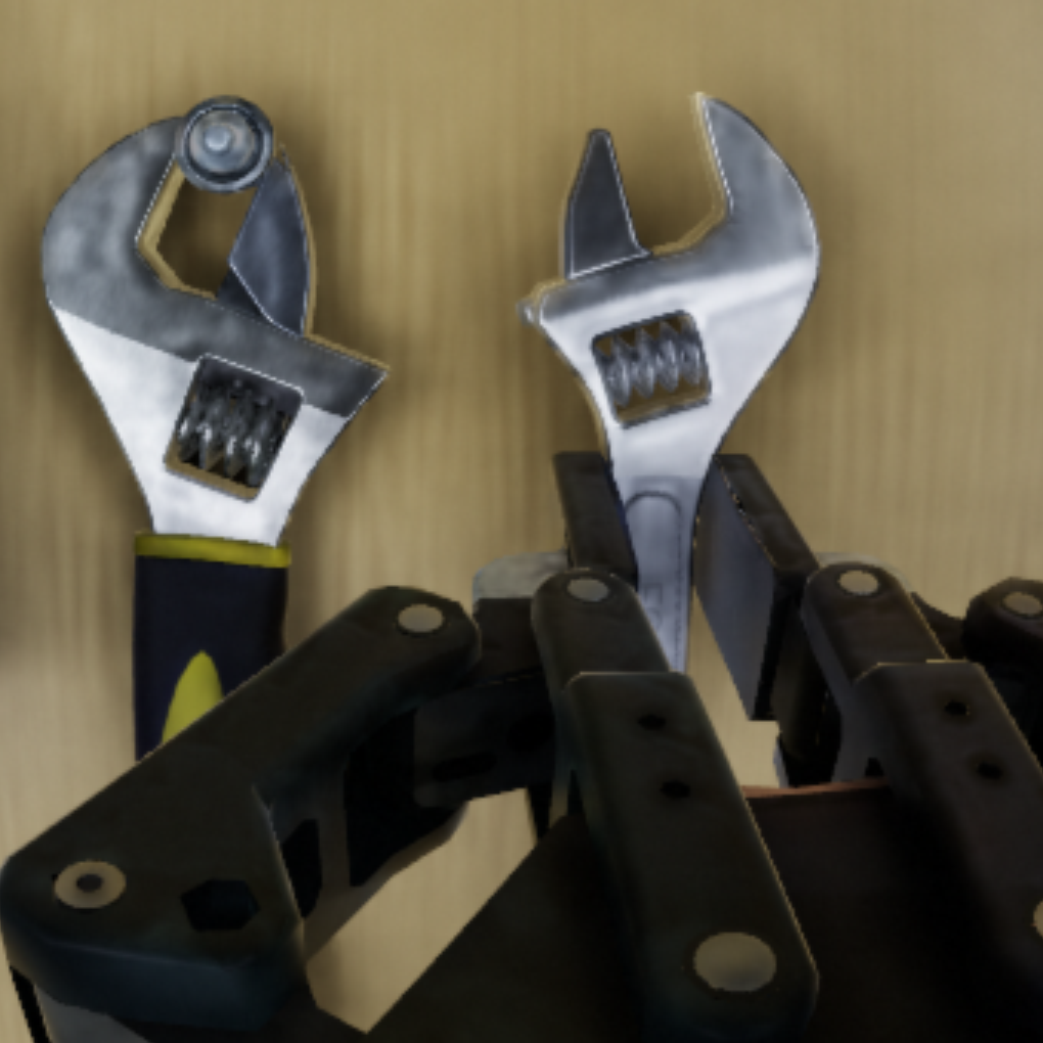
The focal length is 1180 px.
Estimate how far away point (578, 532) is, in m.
0.14
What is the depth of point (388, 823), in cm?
12.1
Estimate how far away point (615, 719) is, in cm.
9.5
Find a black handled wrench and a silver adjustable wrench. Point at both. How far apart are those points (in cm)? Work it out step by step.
Black handled wrench: at (161, 326), depth ≈ 17.4 cm
Silver adjustable wrench: at (658, 449), depth ≈ 16.4 cm
Offset in the image plane ≈ 7.4 cm
Depth offset = 17.4 − 16.4 = 1.0 cm
Straight-line distance = √(offset in the image plane² + depth offset²) = √(7.4² + 1.0²) = 7.5 cm
